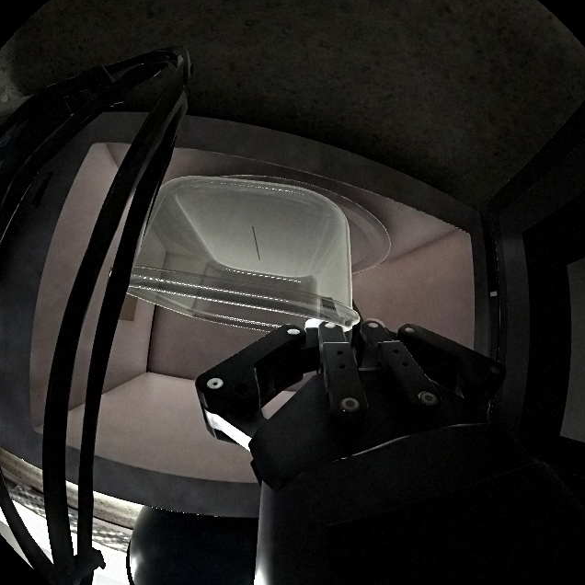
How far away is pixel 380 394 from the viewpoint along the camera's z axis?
0.083 meters

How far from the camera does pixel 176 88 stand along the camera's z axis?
37 mm

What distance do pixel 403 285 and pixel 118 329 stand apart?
1.089ft

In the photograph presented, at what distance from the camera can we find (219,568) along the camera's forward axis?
9.2cm

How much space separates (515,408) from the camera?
123 mm

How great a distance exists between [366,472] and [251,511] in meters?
0.136

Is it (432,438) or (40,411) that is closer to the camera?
(432,438)

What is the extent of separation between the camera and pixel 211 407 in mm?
81

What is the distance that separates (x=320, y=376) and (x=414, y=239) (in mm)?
220

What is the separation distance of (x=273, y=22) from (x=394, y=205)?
16.6 cm

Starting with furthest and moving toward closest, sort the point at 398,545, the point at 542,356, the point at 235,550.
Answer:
the point at 542,356 → the point at 235,550 → the point at 398,545

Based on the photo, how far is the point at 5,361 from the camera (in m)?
0.089

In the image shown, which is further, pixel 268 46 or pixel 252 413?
pixel 268 46

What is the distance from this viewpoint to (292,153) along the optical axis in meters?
0.160

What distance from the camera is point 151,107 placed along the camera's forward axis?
0.157 m

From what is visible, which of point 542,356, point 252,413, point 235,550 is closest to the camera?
point 252,413

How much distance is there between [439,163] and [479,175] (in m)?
0.046

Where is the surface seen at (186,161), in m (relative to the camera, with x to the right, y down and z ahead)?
(-0.080, -0.099, 0.170)

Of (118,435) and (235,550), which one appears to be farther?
(118,435)

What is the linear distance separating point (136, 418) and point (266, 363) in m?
0.164

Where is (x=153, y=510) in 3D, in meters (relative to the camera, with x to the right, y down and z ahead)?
(-0.114, 0.178, 0.140)

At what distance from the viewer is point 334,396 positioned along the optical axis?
75 mm

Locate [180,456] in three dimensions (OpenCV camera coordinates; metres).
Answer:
(-0.072, 0.106, 0.136)
